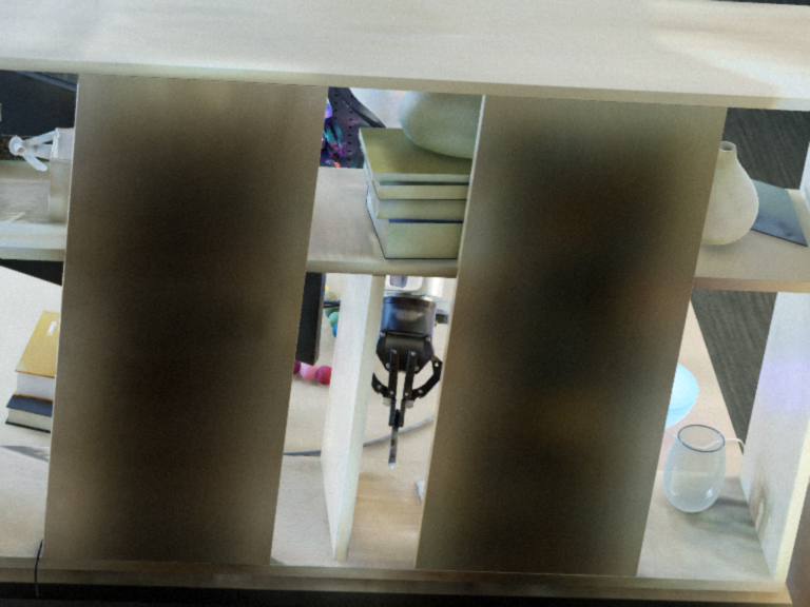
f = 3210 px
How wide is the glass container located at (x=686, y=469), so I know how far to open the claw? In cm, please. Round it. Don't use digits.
eight centimetres
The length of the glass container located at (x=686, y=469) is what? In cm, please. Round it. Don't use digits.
twelve centimetres
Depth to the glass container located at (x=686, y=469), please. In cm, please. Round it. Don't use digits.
four hundred thirty-seven centimetres
